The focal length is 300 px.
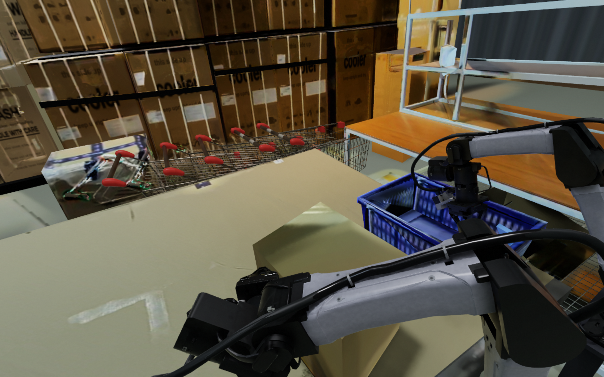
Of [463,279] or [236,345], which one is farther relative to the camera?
[236,345]

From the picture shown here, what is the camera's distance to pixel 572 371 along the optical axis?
77.4 cm

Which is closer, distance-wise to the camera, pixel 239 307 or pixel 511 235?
pixel 511 235

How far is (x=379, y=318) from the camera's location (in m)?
0.30

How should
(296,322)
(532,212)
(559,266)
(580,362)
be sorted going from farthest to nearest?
(532,212) → (559,266) → (580,362) → (296,322)

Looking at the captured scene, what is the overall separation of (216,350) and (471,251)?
10.07 inches

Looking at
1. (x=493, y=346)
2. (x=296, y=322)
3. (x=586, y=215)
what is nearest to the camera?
(x=296, y=322)

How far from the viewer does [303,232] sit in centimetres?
70.5

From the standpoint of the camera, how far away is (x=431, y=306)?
0.950ft

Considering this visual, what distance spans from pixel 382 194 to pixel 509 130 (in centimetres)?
40.9

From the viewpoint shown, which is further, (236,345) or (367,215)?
(367,215)

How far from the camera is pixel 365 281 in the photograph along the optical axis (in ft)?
1.01

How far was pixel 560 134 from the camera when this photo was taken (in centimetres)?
61.4

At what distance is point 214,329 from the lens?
0.34m

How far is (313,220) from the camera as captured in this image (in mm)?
745

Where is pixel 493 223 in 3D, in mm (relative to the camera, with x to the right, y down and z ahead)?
(578, 106, 914)

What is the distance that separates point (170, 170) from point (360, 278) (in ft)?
4.68

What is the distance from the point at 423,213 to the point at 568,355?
0.86 meters

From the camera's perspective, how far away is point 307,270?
23.53 inches

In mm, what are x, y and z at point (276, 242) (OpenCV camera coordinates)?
(-58, 122, 680)

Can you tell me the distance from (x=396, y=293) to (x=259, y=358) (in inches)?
6.02

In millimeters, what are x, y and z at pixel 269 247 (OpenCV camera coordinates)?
(-72, 131, 667)

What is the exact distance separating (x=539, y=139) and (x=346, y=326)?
63.8 centimetres
